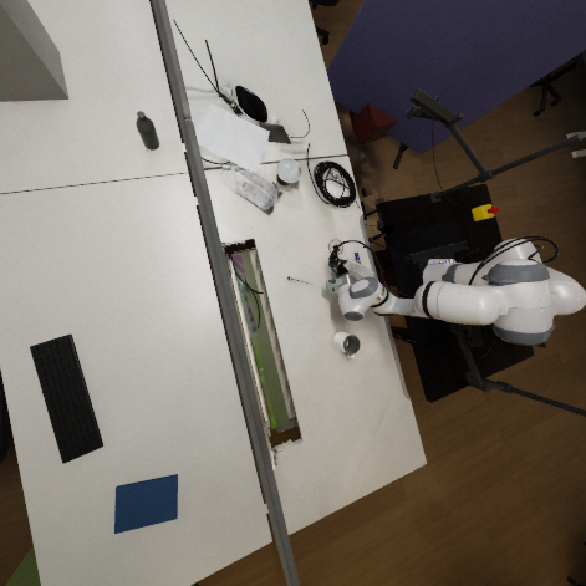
Between pixel (244, 103) and pixel (83, 251), the lens is nearest to pixel (83, 251).
The translucent plastic bag at (232, 173) has a depth from the camera of 102.1 cm.
Between the white paper sheet at (232, 131) and pixel (478, 360), the one lying at greater depth is pixel (478, 360).
Pixel (39, 118) appears at a camera distance of 77.2 cm.
The translucent plastic bag at (232, 173) lies at a distance from the white paper sheet at (232, 131) of about 20.0 cm.
Of pixel (337, 345) and pixel (164, 296), the lower depth value goes to pixel (164, 296).
The z-distance from the camera to pixel (325, 178) is 119.3 cm.
